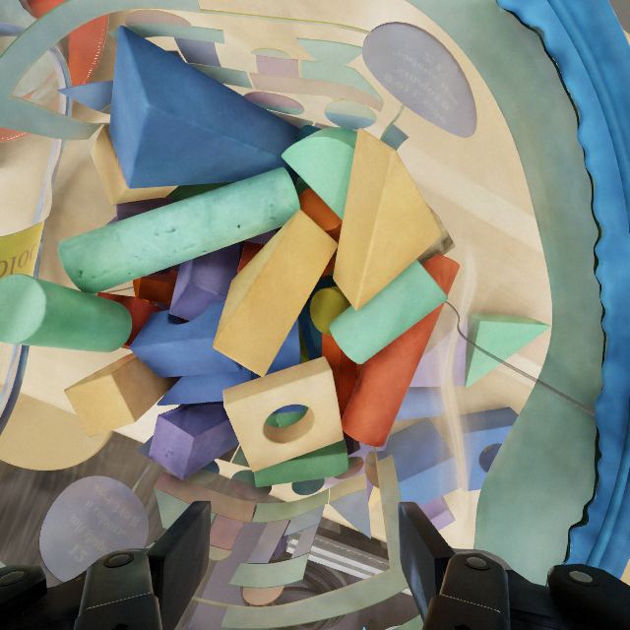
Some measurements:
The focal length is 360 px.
To line the gripper up with the tan block at (317, 384), it needs to move 0.5 centimetres to the right.
Before approaching the long green cylinder at (204, 229), the arm must first move 6.7 centimetres to the left and 14.3 centimetres up.
Considering the point at (375, 337) and the point at (331, 317), the one nearest the gripper tips turns out to be the point at (375, 337).
